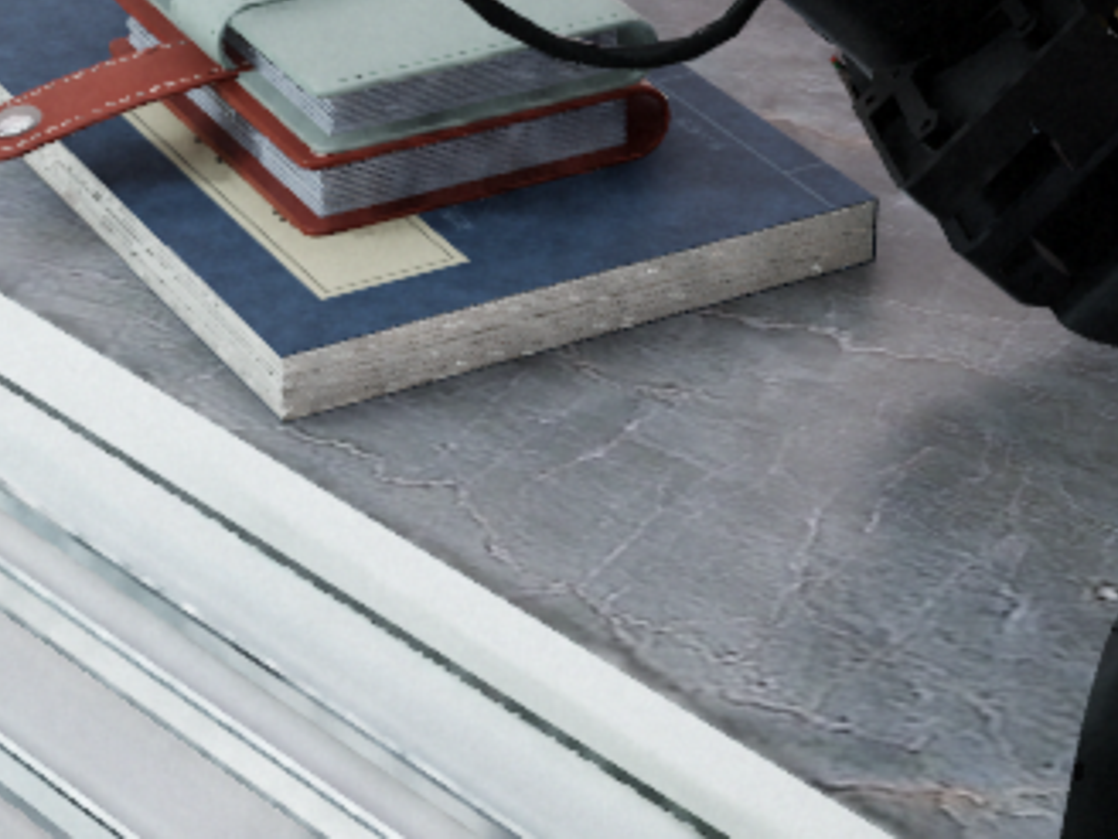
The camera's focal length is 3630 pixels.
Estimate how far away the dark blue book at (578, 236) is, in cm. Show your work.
True span ≈ 14.4 cm
Opposite edges: (130, 269), (875, 215)
Apparent span = √((875 − 130)² + (269 − 215)²) = 747 px
Distance from the camera = focal length × true span ÷ apparent span = 3630 × 14.4 ÷ 747 = 70.0 cm
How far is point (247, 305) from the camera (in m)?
0.67
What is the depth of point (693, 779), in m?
0.58
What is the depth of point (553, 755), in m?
0.60
